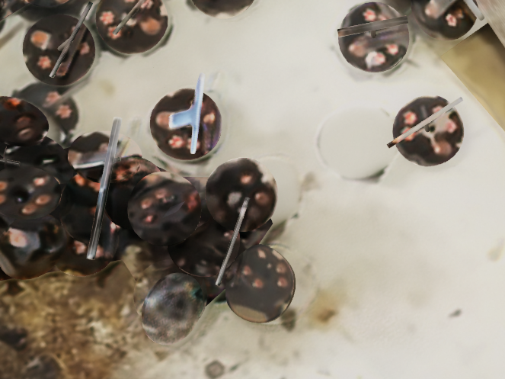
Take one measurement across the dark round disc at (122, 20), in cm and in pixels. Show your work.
True size ~ 2.5 cm
Edges: (96, 26), (166, 11)
Apparent size = sqrt((166 - 96)**2 + (26 - 11)**2) = 72 px
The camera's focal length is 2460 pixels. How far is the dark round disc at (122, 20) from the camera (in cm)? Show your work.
Distance = focal length * true size / apparent size = 2460 * 2.5 / 72 = 85.4 cm
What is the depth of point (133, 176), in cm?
84.8
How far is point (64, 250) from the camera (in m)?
0.844
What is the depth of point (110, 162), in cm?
84.2
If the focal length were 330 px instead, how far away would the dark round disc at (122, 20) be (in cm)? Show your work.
Distance = focal length * true size / apparent size = 330 * 2.5 / 72 = 11.5 cm
